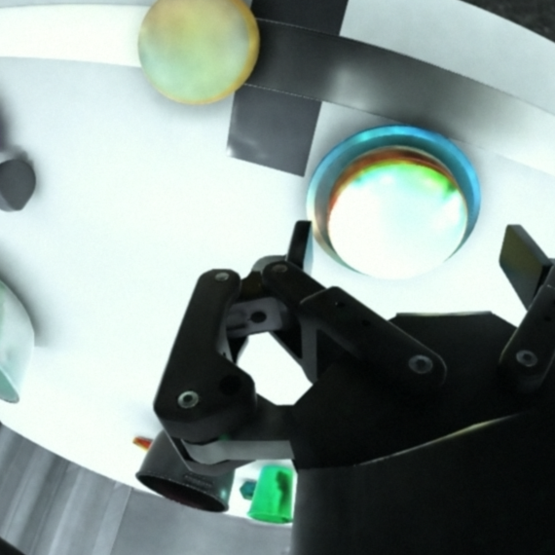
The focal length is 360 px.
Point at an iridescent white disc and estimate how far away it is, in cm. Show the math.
Position in the image: (374, 230)
Endpoints: (327, 218), (467, 218)
Apparent size = 467 − 327 = 140 px
Physical size ≈ 7.1 cm
Distance = focal length × physical size ÷ apparent size = 360 × 7.1 ÷ 140 = 18.3 cm
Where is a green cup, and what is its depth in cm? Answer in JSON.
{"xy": [275, 491], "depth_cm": 38.3}
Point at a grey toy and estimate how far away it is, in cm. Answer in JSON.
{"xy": [16, 176], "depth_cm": 19.0}
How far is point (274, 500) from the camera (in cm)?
37.0
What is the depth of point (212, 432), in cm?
6.6
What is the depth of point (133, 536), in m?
0.587
